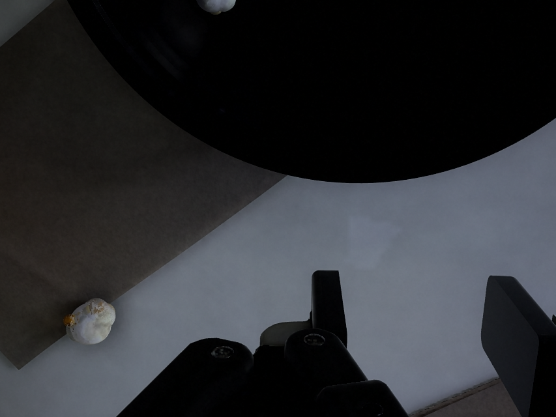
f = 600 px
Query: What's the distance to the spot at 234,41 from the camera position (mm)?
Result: Around 222 mm
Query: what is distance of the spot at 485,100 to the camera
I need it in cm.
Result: Around 18.7 cm
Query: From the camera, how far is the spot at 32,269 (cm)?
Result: Around 25.5 cm
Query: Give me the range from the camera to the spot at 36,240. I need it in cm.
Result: Around 25.2 cm
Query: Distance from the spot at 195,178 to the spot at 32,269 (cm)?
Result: Around 8.1 cm
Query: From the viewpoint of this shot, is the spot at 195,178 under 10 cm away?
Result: No
